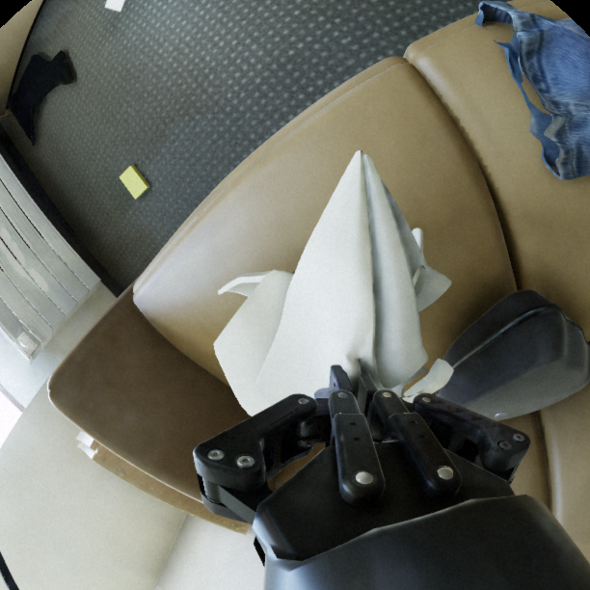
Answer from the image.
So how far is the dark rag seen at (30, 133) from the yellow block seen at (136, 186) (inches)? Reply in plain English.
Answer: From the dark rag seen at (30, 133) to the yellow block seen at (136, 186) it is 30.1 inches.
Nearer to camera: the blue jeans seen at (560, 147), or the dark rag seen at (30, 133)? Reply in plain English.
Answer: For the blue jeans seen at (560, 147) versus the dark rag seen at (30, 133), closer to the camera is the blue jeans.
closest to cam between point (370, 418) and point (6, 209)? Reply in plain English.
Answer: Depth-wise, of point (370, 418) and point (6, 209), the nearer is point (370, 418).
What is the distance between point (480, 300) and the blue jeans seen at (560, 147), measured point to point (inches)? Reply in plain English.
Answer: The direct distance between point (480, 300) and the blue jeans seen at (560, 147) works out to 8.2 inches.
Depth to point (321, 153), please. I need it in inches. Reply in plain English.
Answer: Point (321, 153) appears at a camera distance of 9.9 inches.
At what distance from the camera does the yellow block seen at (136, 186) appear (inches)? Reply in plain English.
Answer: The camera sees the yellow block seen at (136, 186) at a depth of 31.4 inches.
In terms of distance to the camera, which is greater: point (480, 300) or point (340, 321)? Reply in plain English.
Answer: Between point (480, 300) and point (340, 321), the greater distance from the camera belongs to point (480, 300).
